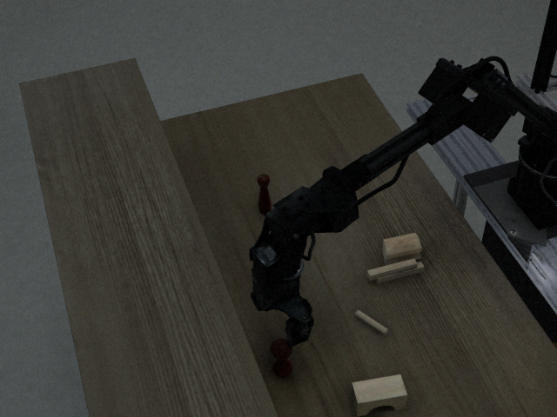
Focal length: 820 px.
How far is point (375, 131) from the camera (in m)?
1.35
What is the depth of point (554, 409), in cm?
98.0
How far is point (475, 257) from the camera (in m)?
1.15
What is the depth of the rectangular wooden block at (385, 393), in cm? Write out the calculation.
Real span: about 6.4 cm
Edges: (352, 400), (406, 390)
Span in pixels = sqrt((406 - 352)^2 + (400 - 390)^2) = 55 px
Distance from the camera = focal length * real span / span in pixels = 820 * 6.4 / 55 = 95.4 cm
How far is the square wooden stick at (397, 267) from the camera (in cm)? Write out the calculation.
Real span: about 7.1 cm
Edges: (367, 275), (416, 262)
Span in pixels = sqrt((416 - 367)^2 + (275 - 262)^2) = 51 px
Distance from the camera = focal length * real span / span in pixels = 820 * 7.1 / 51 = 114.2 cm
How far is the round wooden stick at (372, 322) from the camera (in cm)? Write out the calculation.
Real span: about 5.0 cm
Edges: (356, 311), (387, 332)
Span in pixels = sqrt((387 - 356)^2 + (332 - 311)^2) = 37 px
Distance from the camera = focal length * real span / span in pixels = 820 * 5.0 / 37 = 110.8 cm
